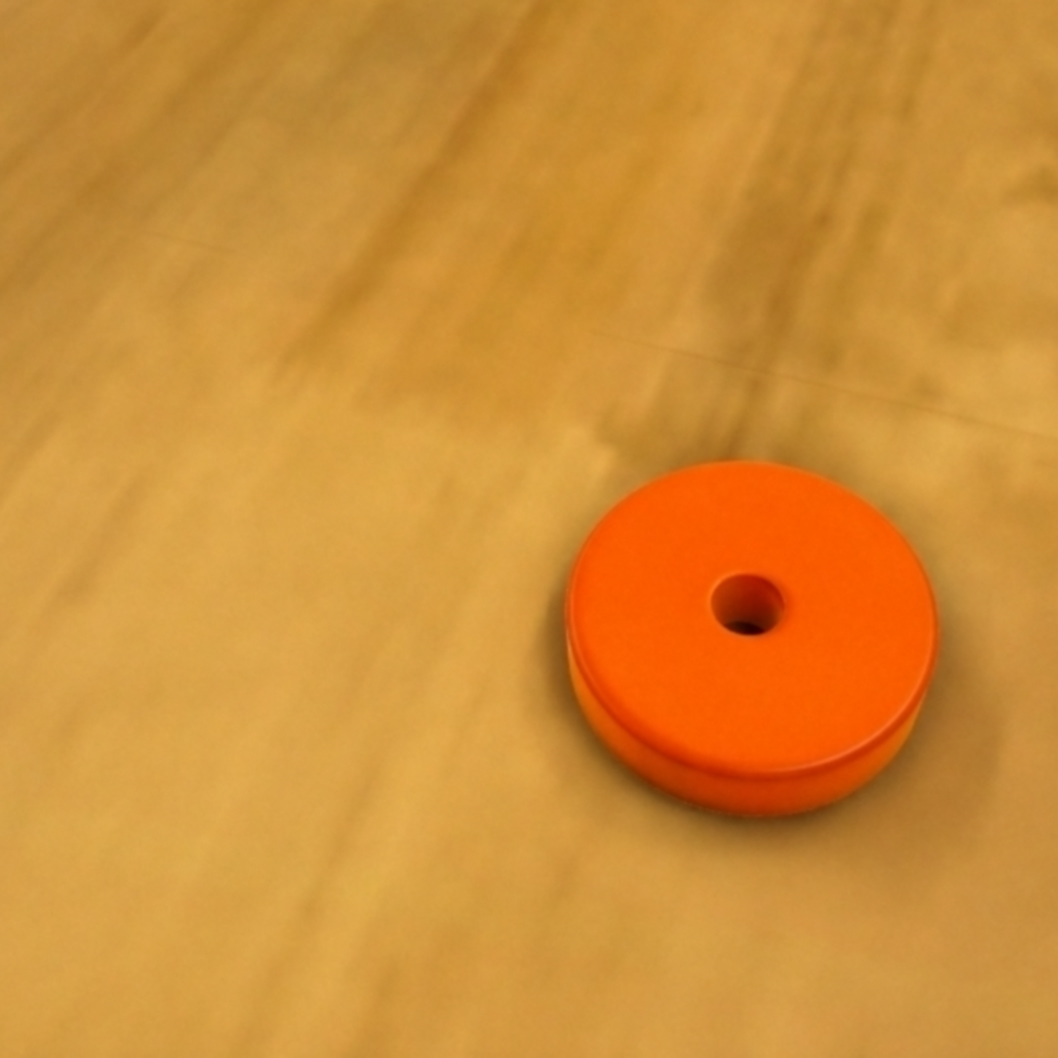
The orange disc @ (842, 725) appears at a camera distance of 12.0 cm.
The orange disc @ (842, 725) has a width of 3.6 cm.
